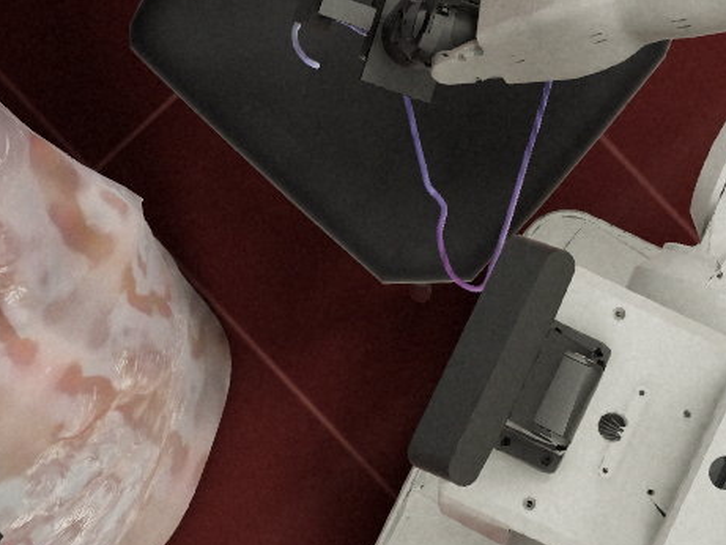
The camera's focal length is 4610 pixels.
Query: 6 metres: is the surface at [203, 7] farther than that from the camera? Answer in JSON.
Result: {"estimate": false}
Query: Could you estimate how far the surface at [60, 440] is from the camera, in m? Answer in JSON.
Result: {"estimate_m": 4.08}
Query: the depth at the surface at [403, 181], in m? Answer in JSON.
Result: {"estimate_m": 4.20}
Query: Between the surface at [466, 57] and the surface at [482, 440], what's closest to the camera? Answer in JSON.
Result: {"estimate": "surface at [482, 440]"}
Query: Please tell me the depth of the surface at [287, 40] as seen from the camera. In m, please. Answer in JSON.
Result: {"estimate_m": 4.21}
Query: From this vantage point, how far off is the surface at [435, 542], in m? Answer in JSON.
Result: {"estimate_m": 4.38}
